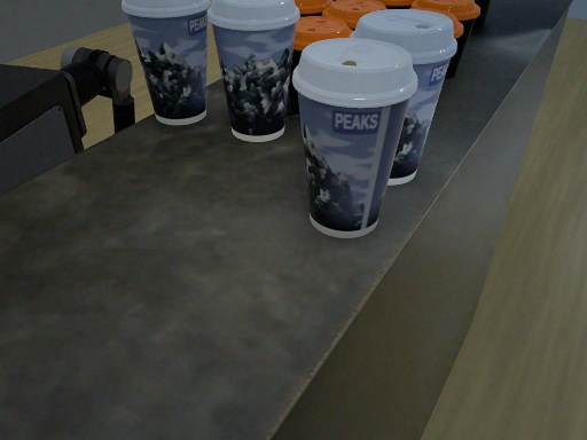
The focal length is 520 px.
From this vantage point, how far off is the cup at pixel 171,48?
A: 54.2 centimeters
B: 30.5 centimeters
Answer: A
Give me the depth of the spot at pixel 409,138.
A: 90.9 centimeters
B: 46.9 centimeters
Answer: B
I'd like the distance from the camera to the spot at pixel 234,7.
A: 75.8 centimeters
B: 48.1 centimeters
Answer: B
For the spot at pixel 38,78 and the spot at pixel 420,109, which is farther from the camera?
A: the spot at pixel 38,78
B: the spot at pixel 420,109
Answer: A
